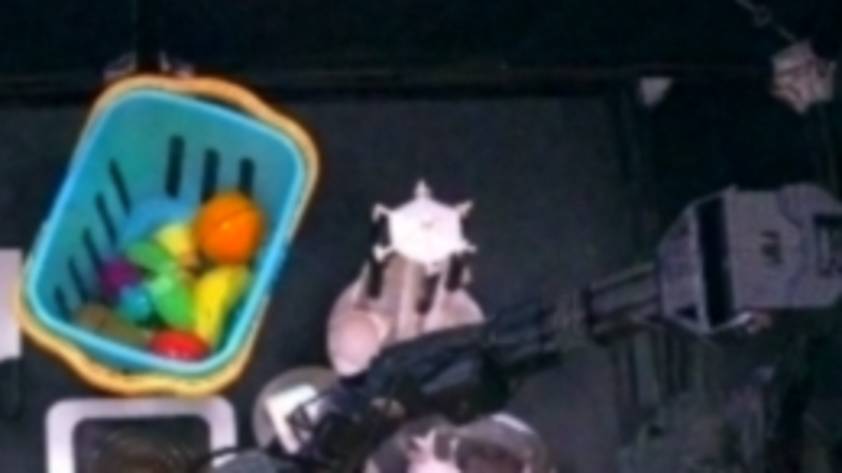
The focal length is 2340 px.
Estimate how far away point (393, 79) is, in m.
2.090
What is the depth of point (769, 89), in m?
2.143
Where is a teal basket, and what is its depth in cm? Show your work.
Position in the image: (147, 115)
Edges: (62, 189), (274, 283)
Size in pixels = √((274 − 62)² + (283 − 189)²) = 232 px
True size ≈ 18.8 cm
Depth = focal length × true size / size in pixels = 2340 × 18.8 / 232 = 189.6 cm
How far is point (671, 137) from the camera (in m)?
2.120
